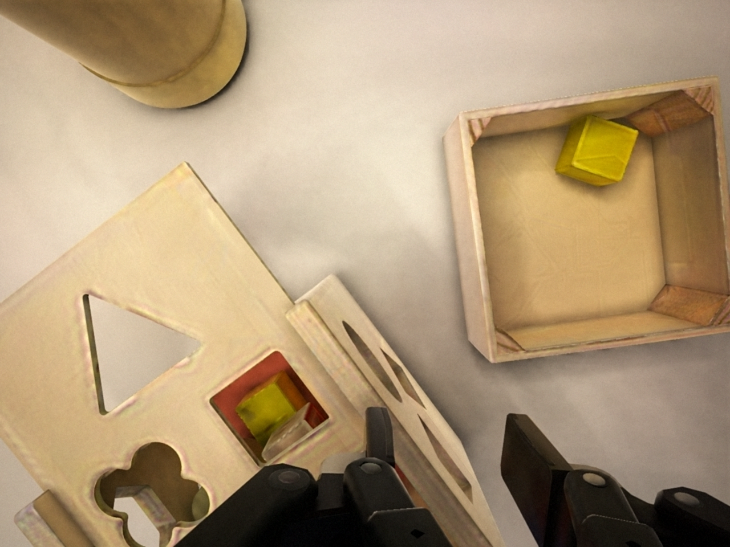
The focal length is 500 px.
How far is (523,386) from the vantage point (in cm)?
32.6

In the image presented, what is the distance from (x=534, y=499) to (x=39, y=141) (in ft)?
1.131

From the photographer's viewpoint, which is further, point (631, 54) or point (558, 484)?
point (631, 54)

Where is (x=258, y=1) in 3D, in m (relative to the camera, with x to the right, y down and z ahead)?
(-0.066, -0.169, 0.311)

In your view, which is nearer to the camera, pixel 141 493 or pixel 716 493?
pixel 141 493

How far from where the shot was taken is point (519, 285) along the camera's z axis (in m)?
0.317

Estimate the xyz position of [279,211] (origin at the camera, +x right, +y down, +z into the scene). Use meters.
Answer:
(-0.054, -0.040, 0.320)

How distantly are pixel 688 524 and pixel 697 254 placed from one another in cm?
22.2

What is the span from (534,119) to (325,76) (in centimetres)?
13.0

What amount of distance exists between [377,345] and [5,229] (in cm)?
25.3

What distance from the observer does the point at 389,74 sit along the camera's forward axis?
31.3 centimetres

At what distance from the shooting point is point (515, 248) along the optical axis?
12.41 inches

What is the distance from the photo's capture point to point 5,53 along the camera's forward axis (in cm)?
31.5

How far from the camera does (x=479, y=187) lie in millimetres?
313

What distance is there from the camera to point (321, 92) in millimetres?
314

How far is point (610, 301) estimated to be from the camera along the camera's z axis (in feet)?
1.039

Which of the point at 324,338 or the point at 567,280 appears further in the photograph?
the point at 567,280
